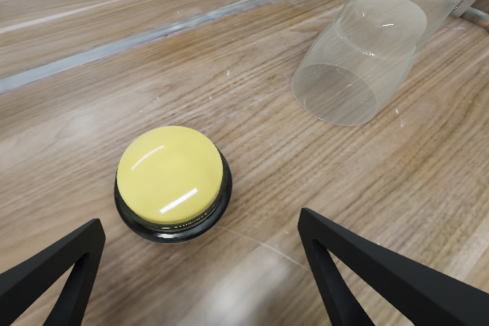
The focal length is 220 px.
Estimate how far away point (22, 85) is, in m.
0.216
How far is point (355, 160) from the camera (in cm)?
19.3
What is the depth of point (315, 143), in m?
0.200
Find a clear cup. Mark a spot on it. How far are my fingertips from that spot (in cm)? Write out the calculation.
Where the fingertips would meet: at (203, 222), depth: about 10.9 cm
Clear cup: at (336, 76), depth: about 18.1 cm
Ahead = object depth - fingertip depth = 18.1 - 10.9 = 7.2 cm
Right of the fingertips: about 10.8 cm
Down from the fingertips: about -9.9 cm
Distance = sqrt(ahead^2 + right^2 + down^2) = sqrt(7.2^2 + 10.8^2 + (-9.9)^2) = 16.3 cm
